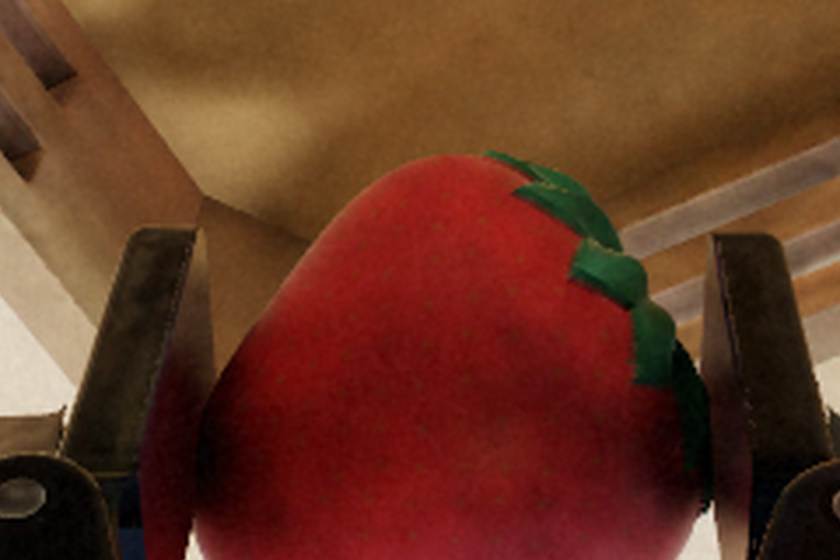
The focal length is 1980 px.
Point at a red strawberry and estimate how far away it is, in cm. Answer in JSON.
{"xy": [386, 376], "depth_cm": 16.9}
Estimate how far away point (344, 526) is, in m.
0.17
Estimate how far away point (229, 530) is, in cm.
17.5
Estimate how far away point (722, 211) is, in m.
0.31
